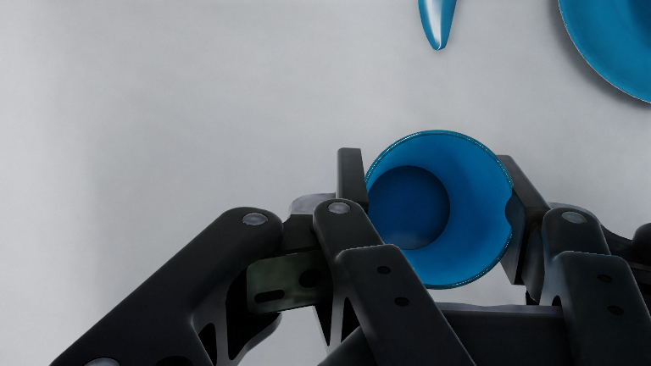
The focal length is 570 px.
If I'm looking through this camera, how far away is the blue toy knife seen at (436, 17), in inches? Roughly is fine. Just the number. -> 9
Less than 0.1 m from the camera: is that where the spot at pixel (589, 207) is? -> no
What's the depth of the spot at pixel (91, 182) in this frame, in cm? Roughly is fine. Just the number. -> 23
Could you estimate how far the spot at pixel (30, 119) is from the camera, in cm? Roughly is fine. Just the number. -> 23
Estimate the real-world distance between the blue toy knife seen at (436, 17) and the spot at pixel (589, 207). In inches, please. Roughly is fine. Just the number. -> 4
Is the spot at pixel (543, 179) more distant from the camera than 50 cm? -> no
